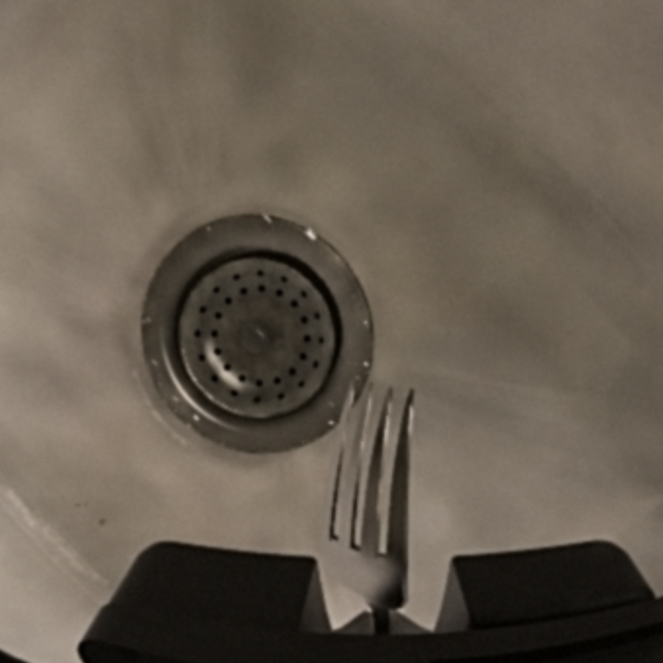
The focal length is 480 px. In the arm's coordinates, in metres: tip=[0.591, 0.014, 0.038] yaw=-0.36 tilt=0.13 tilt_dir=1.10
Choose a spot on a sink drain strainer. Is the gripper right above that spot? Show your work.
Sink drain strainer: pixel (281, 338)
Going straight down, the gripper lands at: (375, 501)
Error right in the image ≈ -0.049 m
Error up in the image ≈ 0.073 m
Image right, in the arm's axes = (cos(yaw), sin(yaw)) = (cos(-0.36), sin(-0.36)) = (0.936, -0.352)
Image up, in the arm's axes = (-sin(yaw), cos(yaw)) = (0.352, 0.936)
Move = error right * image right + error up * image up = -0.049 * (0.936, -0.352) + 0.073 * (0.352, 0.936) = (-0.020, 0.086) m
Target = tip + move = (0.591, 0.014) + (-0.020, 0.086) = (0.571, 0.100) m
Length of the move = sqrt((-0.020)^2 + 0.086^2) = 0.088 m
Lined up (within 0.02 m)? 0.088 >= 0.02, so no
